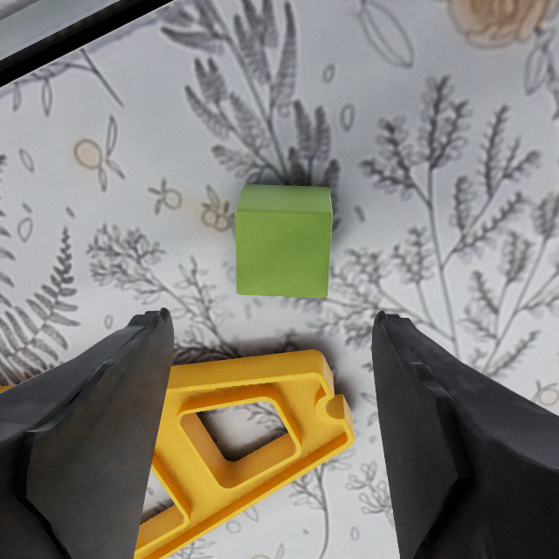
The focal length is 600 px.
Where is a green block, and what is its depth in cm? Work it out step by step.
Location: (286, 255)
Opposite edges: (236, 239), (330, 242)
Span in the image = √((330 − 236)² + (242 − 239)²) = 94 px
True span ≈ 2.6 cm
Distance from the camera = focal length × true span / span in the image = 600 × 2.6 / 94 = 16.6 cm
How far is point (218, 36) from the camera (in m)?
0.16
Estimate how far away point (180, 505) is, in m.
0.22
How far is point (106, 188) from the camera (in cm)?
18.3
